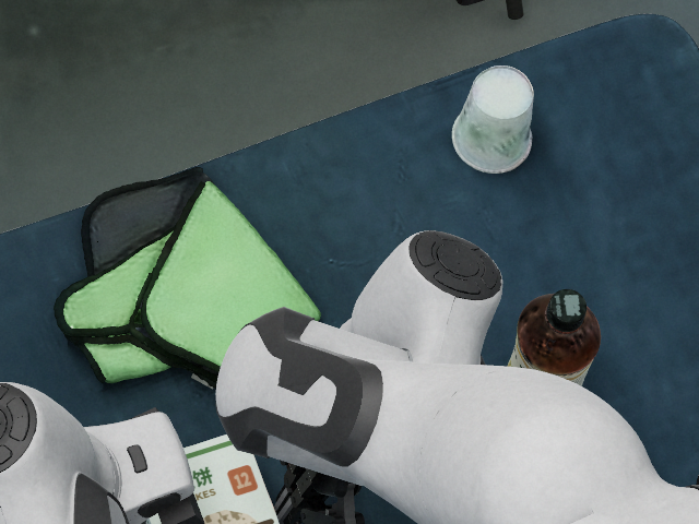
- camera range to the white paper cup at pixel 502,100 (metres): 1.68
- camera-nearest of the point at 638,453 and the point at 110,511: point at 638,453
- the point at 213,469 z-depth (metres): 1.53
